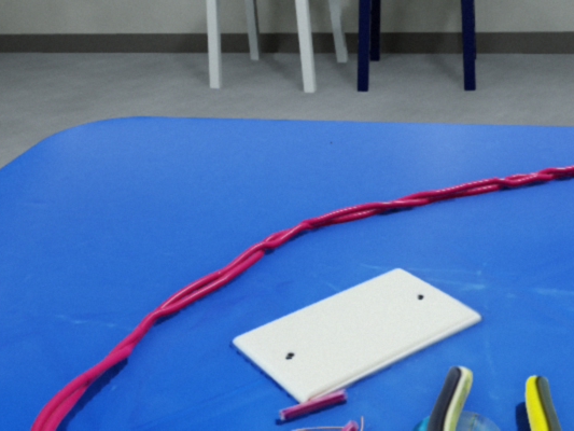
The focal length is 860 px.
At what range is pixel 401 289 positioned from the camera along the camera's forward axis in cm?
46.9

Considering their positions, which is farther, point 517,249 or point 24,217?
point 24,217

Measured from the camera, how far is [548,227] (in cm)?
53.0

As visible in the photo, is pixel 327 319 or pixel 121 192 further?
pixel 121 192

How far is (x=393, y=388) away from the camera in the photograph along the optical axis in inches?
15.62

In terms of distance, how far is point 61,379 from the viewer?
422 millimetres

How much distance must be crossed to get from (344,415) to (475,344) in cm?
8.3

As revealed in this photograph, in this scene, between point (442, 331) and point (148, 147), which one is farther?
point (148, 147)

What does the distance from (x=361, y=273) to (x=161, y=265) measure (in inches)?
4.81

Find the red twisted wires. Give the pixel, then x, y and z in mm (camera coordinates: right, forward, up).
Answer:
[59, 412], at (-95, 362, -83)

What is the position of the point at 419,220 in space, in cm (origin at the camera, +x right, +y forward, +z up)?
(8.5, 55.2, -0.3)

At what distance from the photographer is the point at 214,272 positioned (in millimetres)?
495

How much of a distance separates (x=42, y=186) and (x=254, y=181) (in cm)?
16.2

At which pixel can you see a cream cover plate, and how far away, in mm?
[389, 306], 454 mm

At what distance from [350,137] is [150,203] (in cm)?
18.2

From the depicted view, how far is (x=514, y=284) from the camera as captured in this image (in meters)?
0.47

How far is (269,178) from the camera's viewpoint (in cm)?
63.3

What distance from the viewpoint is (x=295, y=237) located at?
54.3 centimetres

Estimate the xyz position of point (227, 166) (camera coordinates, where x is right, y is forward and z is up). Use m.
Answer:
(-0.045, 0.660, 0.038)
